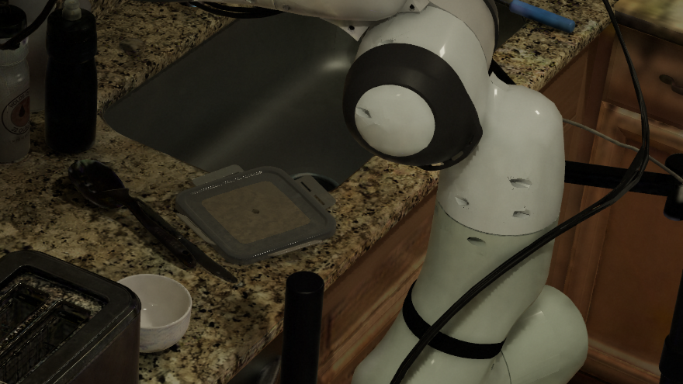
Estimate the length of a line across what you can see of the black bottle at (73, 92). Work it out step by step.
True size ≈ 7.3 cm
Edge pixels: (44, 92), (97, 92)
Size in pixels = 97 − 44 = 53 px
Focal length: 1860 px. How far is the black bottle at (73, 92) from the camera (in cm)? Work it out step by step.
Distance from the camera = focal length × true size ÷ size in pixels = 1860 × 7.3 ÷ 53 = 256.2 cm
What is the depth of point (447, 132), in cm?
150.9
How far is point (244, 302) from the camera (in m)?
2.360
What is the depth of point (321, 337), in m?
2.551
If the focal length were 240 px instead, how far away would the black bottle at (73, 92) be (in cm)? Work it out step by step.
Distance from the camera = focal length × true size ÷ size in pixels = 240 × 7.3 ÷ 53 = 33.1 cm
